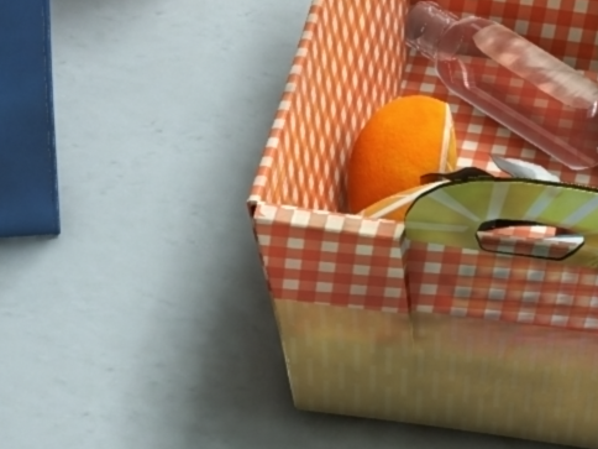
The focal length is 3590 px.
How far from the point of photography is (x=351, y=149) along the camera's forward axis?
4.220 ft

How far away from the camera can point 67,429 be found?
121.7cm

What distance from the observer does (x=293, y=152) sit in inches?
47.31

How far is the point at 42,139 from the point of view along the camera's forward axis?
1.272 meters

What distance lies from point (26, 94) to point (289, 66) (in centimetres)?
15.6

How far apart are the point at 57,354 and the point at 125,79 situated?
6.44 inches

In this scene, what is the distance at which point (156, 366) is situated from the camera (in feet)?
4.079

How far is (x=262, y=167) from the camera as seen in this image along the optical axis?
117.0 centimetres

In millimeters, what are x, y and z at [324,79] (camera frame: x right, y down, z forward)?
(9, -50, 1248)

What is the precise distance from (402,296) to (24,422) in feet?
0.472

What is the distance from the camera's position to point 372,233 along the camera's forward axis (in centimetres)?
114.5

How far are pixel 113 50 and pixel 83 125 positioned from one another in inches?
1.97

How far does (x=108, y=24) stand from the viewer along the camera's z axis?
1404 millimetres

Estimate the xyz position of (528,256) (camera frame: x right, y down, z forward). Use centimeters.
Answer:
(7.3, 1.0, 114.4)
